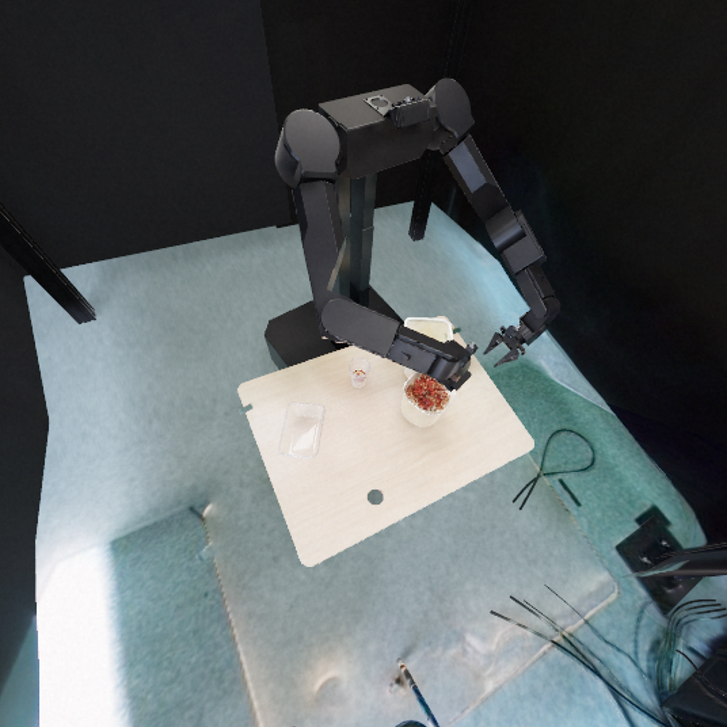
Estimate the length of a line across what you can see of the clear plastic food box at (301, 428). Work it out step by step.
Actual span ≈ 16.2 cm
Opposite edges: (297, 456), (306, 403)
Span in the image = √((306 − 297)² + (456 − 403)²) = 54 px
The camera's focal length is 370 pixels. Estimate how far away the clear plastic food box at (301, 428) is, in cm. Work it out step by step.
Depth = focal length × actual span ÷ span in the image = 370 × 16.2 ÷ 54 = 111.0 cm
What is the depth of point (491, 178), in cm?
101.5
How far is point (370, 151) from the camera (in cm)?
84.6
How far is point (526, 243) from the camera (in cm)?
106.6
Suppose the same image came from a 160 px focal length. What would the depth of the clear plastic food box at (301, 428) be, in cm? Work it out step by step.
Depth = focal length × actual span ÷ span in the image = 160 × 16.2 ÷ 54 = 48.0 cm
